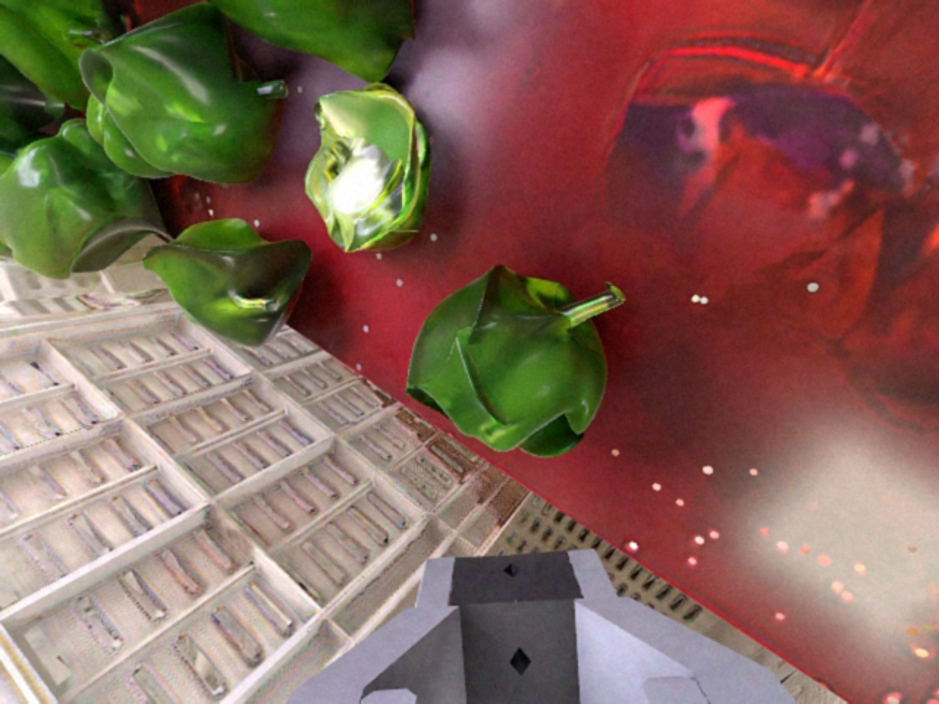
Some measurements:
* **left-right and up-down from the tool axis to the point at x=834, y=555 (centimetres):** right 14.2; down 5.0
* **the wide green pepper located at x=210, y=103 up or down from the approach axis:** up
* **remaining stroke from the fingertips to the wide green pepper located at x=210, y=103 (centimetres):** 15.8
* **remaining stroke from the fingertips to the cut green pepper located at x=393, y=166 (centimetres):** 16.3
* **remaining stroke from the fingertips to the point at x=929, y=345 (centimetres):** 9.1
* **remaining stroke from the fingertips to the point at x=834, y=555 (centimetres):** 11.7
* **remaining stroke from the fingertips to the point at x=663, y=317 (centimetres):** 12.9
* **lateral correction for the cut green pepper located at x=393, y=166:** left
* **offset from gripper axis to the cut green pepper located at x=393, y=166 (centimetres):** left 4.9; up 12.4
